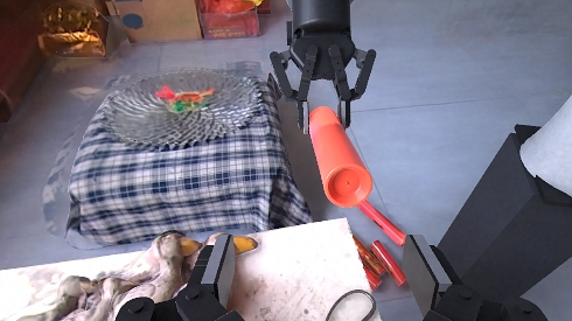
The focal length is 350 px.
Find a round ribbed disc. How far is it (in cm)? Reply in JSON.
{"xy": [186, 112], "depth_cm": 108.0}
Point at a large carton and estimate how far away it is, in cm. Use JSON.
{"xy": [162, 14], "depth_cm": 176.4}
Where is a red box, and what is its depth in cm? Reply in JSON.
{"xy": [222, 22], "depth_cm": 188.7}
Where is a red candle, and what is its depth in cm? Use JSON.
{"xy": [340, 165], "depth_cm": 26.4}
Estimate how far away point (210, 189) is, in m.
0.91
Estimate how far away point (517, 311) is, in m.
0.12
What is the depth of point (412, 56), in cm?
179.5
